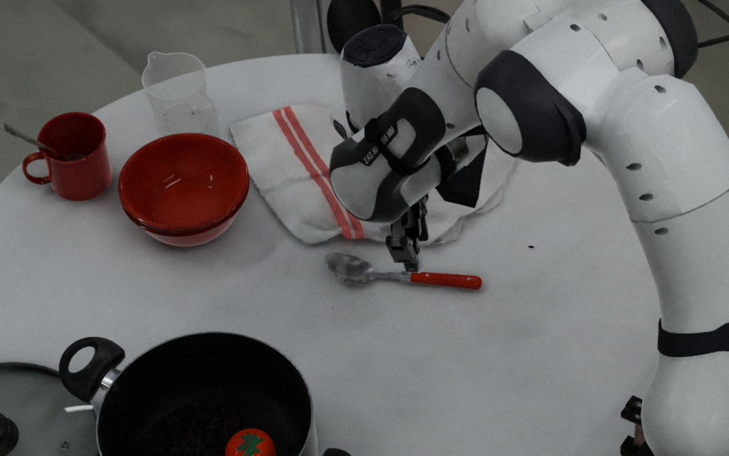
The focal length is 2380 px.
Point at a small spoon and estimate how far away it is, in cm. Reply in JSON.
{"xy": [352, 266], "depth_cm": 290.8}
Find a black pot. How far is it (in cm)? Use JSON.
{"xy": [224, 372], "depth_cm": 278.6}
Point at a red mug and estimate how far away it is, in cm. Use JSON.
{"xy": [72, 186], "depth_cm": 299.4}
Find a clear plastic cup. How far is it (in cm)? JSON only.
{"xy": [166, 93], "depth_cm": 309.6}
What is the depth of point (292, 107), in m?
3.08
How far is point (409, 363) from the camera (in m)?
2.81
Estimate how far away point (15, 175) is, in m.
3.06
